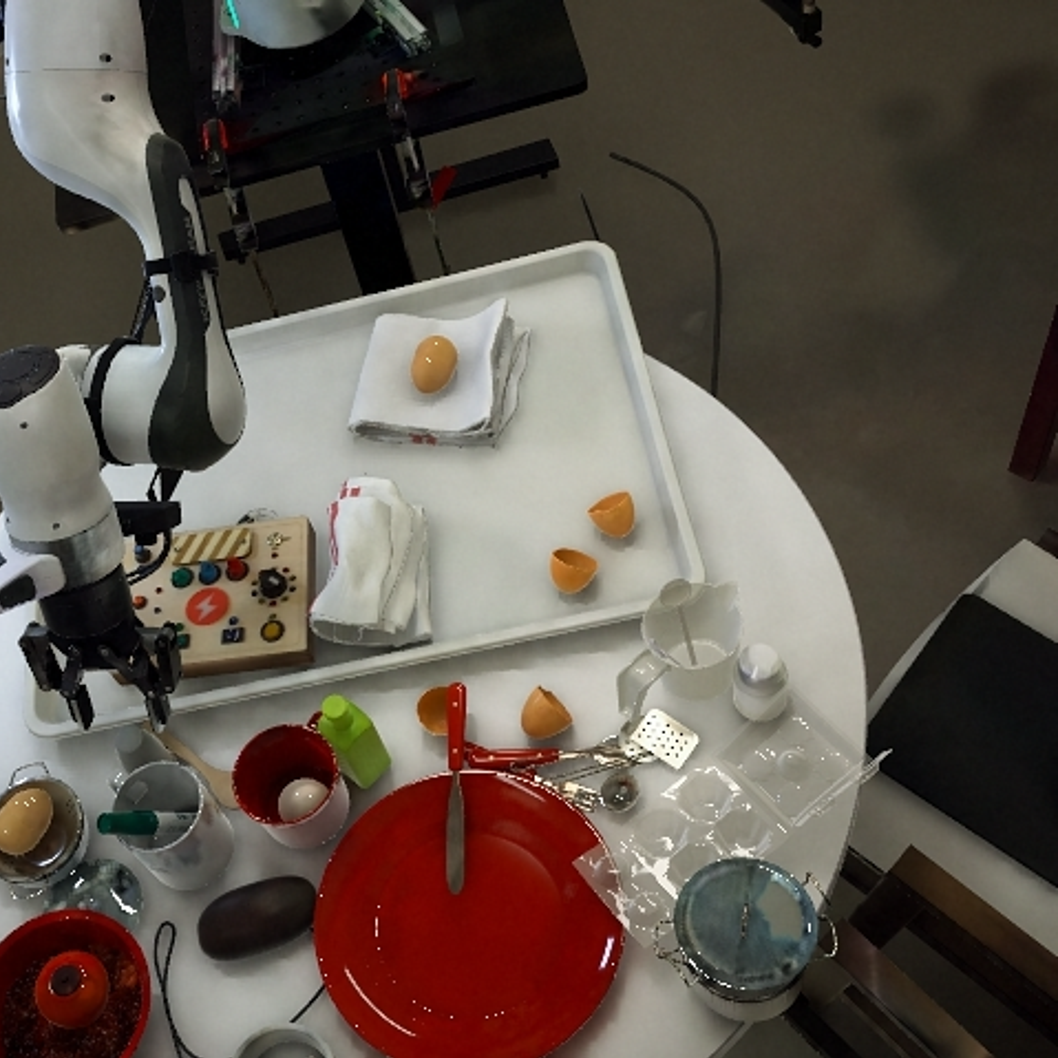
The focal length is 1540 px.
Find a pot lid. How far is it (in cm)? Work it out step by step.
Pixel: (767, 928)
Endpoints: (673, 923), (817, 923)
Apparent size = 817 − 673 = 144 px
Actual size ≈ 10.3 cm
Distance from the camera = focal length × actual size / apparent size = 1540 × 10.3 / 144 = 110.2 cm
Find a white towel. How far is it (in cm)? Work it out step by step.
Pixel: (365, 575)
Endpoints: (369, 477), (369, 644)
Apparent size = 644 − 477 = 167 px
Actual size ≈ 16.0 cm
Distance from the camera = focal length × actual size / apparent size = 1540 × 16.0 / 167 = 147.5 cm
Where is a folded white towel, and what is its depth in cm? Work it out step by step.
Pixel: (389, 398)
Endpoints: (364, 364), (520, 376)
Apparent size = √((520 − 364)² + (376 − 364)²) = 156 px
Actual size ≈ 16.1 cm
Distance from the camera = focal length × actual size / apparent size = 1540 × 16.1 / 156 = 158.9 cm
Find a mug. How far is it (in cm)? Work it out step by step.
Pixel: (252, 780)
Endpoints: (270, 729), (308, 847)
Apparent size = √((308 − 270)² + (847 − 729)²) = 124 px
Actual size ≈ 11.0 cm
Distance from the camera = focal length × actual size / apparent size = 1540 × 11.0 / 124 = 136.6 cm
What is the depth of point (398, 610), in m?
1.41
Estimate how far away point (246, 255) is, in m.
2.74
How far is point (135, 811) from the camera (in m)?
1.30
